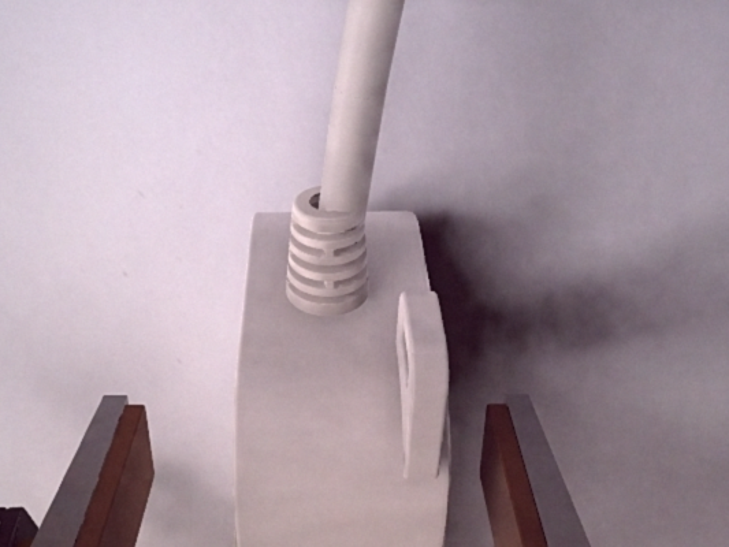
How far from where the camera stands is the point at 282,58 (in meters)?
0.168

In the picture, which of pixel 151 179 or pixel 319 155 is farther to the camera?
pixel 151 179

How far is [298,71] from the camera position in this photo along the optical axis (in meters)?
0.167

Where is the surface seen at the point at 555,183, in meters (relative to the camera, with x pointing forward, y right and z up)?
(0.141, 0.032, 0.015)

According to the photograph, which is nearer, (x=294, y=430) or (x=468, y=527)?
(x=294, y=430)

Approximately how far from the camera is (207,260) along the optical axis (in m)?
0.222

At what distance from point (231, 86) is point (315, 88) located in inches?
1.00

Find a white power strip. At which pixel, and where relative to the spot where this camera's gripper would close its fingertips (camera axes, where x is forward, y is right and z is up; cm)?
[316,356], offset (-1.5, 0.1, 1.5)

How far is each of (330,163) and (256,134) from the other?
2.75 inches

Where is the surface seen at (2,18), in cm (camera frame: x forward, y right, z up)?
(23.2, -10.1, 7.1)

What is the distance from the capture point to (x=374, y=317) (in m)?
0.128

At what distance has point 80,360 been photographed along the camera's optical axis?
31.4 cm

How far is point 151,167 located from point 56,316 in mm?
115

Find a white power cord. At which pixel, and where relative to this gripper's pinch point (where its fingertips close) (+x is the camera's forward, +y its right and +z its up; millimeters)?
[368,37], offset (-29, 8, 57)

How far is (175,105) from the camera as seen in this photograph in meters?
0.199

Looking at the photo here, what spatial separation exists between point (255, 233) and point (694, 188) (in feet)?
0.231

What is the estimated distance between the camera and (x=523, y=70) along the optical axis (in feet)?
0.442

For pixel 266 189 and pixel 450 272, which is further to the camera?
pixel 266 189

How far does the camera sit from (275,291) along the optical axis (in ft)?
0.436
